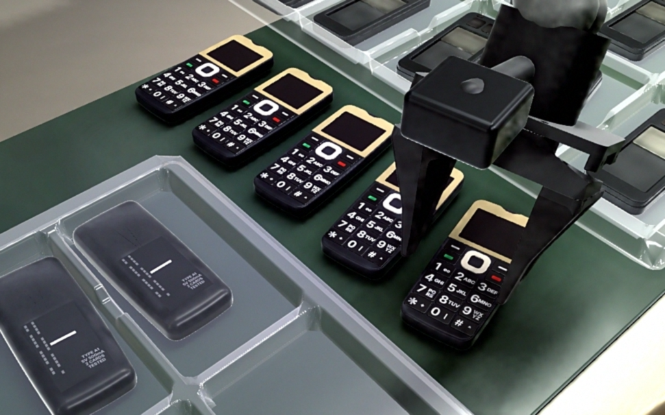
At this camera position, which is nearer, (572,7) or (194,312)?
(572,7)

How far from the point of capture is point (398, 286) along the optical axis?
462mm

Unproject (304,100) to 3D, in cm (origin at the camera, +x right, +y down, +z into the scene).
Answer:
(-2.1, -7.9, 56.9)

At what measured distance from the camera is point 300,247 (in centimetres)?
48.4

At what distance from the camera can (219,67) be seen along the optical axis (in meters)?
0.599

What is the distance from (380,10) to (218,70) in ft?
0.533

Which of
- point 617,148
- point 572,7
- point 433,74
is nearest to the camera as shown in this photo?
point 433,74

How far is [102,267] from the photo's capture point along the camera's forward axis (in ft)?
1.489

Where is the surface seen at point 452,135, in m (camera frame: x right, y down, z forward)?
(0.048, -0.029, 0.306)

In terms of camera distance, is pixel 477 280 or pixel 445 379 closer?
pixel 445 379

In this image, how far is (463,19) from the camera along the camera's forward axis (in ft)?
2.144

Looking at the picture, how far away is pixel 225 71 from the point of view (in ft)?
1.949

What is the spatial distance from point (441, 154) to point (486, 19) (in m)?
0.278

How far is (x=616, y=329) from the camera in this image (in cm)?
44.1

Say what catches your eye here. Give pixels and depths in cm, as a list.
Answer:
- phone [195, 292]: 43.6 cm

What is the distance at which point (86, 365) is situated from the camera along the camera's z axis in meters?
0.401

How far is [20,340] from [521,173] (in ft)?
0.908

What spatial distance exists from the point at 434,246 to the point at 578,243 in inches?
3.65
